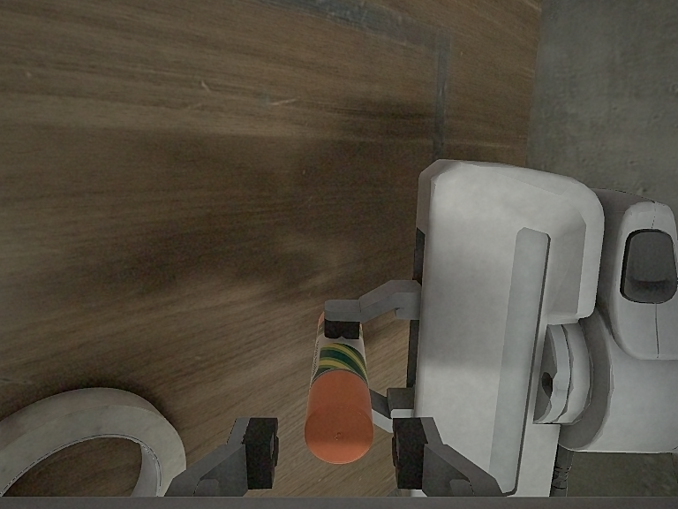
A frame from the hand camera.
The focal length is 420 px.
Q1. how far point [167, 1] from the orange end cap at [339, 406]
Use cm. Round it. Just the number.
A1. 22

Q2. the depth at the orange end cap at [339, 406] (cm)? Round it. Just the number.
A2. 15

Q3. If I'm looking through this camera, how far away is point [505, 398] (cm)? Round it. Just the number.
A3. 21

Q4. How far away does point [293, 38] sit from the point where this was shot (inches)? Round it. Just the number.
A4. 11

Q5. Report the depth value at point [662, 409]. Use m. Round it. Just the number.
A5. 0.18

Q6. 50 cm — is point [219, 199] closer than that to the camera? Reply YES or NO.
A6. YES

